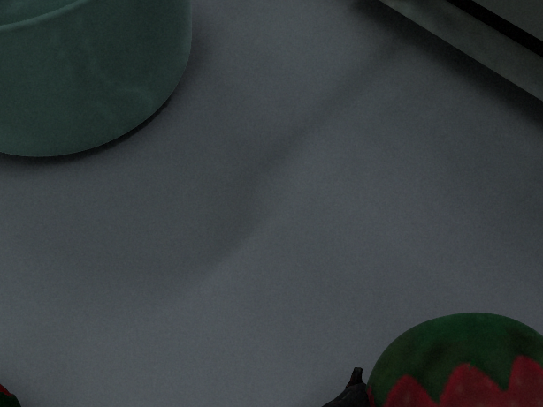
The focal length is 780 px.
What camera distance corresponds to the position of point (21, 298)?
0.929 ft

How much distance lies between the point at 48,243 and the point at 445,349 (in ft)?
0.587

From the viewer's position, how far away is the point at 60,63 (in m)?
0.259

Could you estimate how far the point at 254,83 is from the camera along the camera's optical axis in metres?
0.328

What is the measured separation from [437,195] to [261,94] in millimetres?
85

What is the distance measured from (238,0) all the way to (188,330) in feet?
0.523

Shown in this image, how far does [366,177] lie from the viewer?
0.301 m

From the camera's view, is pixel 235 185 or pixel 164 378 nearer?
pixel 164 378

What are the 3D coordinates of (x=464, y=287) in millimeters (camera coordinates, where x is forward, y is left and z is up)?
(275, -68, -30)

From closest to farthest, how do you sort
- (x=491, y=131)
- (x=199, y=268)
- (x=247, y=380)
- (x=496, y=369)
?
(x=496, y=369) < (x=247, y=380) < (x=199, y=268) < (x=491, y=131)

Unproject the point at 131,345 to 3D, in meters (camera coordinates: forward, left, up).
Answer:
(0.271, 0.048, -0.049)

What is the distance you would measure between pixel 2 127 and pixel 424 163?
15.8cm

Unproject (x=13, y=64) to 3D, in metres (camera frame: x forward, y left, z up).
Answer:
(0.253, 0.083, 0.045)

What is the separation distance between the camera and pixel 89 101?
0.281 metres

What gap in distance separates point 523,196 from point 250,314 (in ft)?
0.366

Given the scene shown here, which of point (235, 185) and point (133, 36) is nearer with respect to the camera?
point (133, 36)

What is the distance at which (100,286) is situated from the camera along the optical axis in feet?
0.931

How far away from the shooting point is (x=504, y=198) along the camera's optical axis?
0.292 meters

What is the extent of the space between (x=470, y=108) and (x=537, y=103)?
2.7cm

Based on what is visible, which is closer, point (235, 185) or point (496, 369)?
point (496, 369)

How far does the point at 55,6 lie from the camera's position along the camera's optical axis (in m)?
0.353

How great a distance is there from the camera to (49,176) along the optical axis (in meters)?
0.310

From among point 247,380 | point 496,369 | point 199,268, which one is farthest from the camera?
point 199,268
